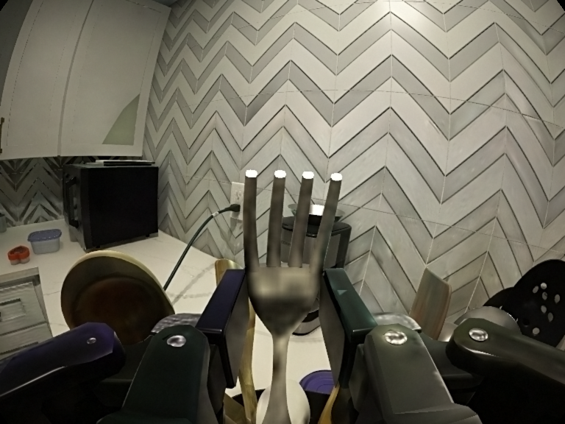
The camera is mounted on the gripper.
Let me know the depth of the heart shaped container seen at (15, 255).
A: 45.4 cm
B: 12.9 cm
C: 24.2 cm
A
Let me know the depth of pixel (118, 289).
A: 19.6 cm
B: 6.2 cm
C: 3.5 cm
D: 11.0 cm
D
Let me know the depth of the black microwave seen at (98, 197).
A: 43.0 cm
B: 25.9 cm
C: 71.4 cm
C
Let me know the depth of the dark cable seen at (231, 207).
A: 144.5 cm
B: 74.4 cm
C: 38.4 cm
D: 19.8 cm
B
Let me know the depth of the silver fork seen at (271, 289).
A: 8.1 cm
B: 13.8 cm
A
